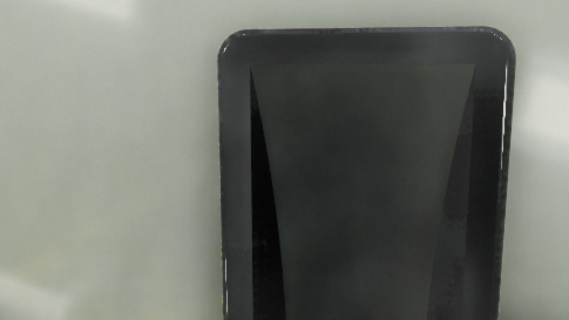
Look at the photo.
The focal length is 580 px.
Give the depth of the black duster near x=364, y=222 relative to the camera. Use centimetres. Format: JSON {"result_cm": 9.5}
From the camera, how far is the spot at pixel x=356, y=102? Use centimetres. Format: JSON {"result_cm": 9.3}
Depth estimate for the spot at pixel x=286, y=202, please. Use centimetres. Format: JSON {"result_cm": 9.8}
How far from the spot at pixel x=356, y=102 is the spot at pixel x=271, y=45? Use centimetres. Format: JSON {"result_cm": 1.7}
